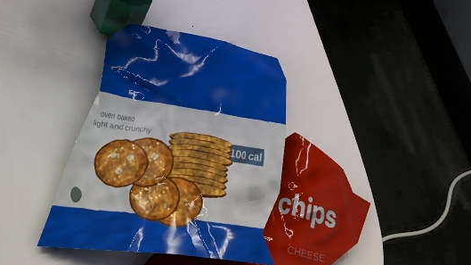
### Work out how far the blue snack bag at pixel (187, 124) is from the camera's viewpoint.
16.4 inches

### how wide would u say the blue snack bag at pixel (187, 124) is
5.2 inches

